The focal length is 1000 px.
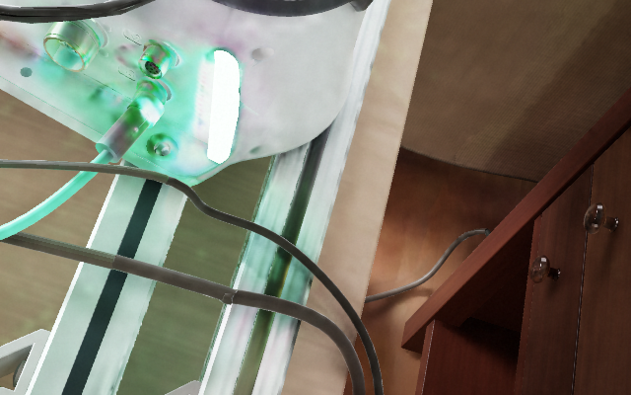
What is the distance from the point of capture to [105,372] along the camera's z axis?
465 millimetres

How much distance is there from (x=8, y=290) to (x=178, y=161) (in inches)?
4.31

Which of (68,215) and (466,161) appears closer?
(68,215)

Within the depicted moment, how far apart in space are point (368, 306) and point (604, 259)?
58.6cm

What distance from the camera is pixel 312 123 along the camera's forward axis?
1.733 ft

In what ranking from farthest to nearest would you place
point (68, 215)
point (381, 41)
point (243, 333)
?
1. point (381, 41)
2. point (68, 215)
3. point (243, 333)

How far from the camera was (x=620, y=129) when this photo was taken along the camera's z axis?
2.780 ft

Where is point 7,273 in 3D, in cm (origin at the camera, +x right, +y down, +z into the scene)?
(-15.8, 3.9, 51.3)

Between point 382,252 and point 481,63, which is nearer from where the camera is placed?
point 481,63

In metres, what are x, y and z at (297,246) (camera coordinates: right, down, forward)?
(-0.009, 0.025, 0.521)

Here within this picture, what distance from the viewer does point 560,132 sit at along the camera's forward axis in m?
1.342

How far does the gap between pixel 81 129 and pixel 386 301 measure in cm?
90.6

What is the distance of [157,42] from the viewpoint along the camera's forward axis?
1.505 feet

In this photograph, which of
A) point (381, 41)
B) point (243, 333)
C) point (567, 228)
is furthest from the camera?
point (567, 228)

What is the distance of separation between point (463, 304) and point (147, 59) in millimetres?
797

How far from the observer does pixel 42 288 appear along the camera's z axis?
20.25 inches

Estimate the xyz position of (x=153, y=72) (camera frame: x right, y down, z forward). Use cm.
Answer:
(-7.5, -5.8, 46.2)

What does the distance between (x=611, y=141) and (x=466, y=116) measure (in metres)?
0.483

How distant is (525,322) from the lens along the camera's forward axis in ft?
3.055

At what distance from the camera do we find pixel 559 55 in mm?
1203

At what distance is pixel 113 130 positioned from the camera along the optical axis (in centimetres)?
46.7

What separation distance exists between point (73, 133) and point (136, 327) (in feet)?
0.442

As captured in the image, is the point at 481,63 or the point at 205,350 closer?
the point at 205,350
